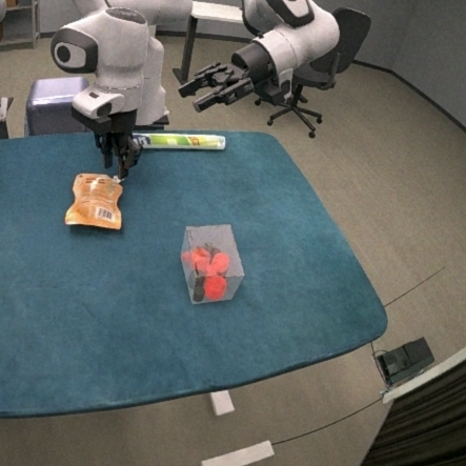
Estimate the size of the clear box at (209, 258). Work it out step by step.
Physical size: about 13.0 cm
Opposite edges: (202, 226), (220, 300)
Apparent size = sqrt((220 - 202)^2 + (300 - 226)^2) = 76 px
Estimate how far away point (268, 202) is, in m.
0.777
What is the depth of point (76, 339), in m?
0.485
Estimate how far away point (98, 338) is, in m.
0.494
